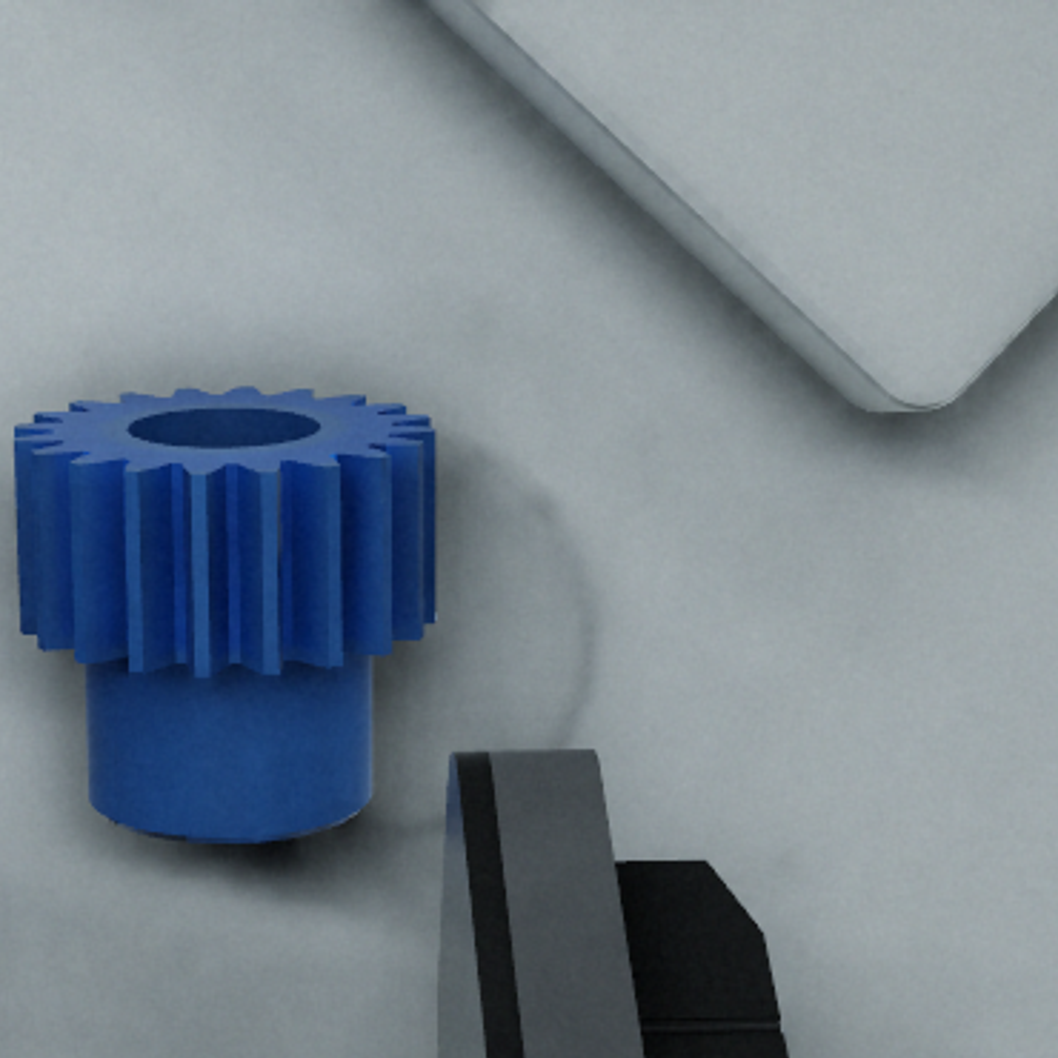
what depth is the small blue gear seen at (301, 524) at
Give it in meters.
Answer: That's 0.164 meters.
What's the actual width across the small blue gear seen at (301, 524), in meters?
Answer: Around 0.022 meters across.
